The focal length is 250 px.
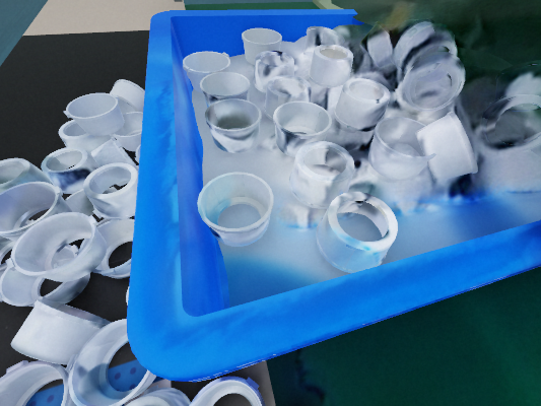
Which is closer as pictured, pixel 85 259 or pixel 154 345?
pixel 154 345

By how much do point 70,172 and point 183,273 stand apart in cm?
25.2

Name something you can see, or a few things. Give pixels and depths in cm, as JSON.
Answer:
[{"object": "white sleeve", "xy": [44, 196], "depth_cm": 25.2}]

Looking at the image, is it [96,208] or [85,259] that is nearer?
[85,259]

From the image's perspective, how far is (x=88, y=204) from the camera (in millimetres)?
285

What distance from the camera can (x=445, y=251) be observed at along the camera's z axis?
0.128 m

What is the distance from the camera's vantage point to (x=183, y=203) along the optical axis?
0.158 m

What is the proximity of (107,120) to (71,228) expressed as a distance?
0.147 meters

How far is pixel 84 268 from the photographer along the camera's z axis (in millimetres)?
211

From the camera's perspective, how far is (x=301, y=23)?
0.354 metres

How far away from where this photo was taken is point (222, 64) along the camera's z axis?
1.043 feet

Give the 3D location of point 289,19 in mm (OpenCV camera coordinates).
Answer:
(29, -260, 347)

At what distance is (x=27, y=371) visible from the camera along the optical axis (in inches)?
7.30

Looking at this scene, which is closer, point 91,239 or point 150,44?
point 91,239

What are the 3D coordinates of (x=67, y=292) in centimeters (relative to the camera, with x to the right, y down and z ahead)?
(-17.0, 7.6, 22.4)

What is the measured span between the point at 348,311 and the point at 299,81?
0.234 meters

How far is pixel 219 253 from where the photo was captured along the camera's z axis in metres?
0.252

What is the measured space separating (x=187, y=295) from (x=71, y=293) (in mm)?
172
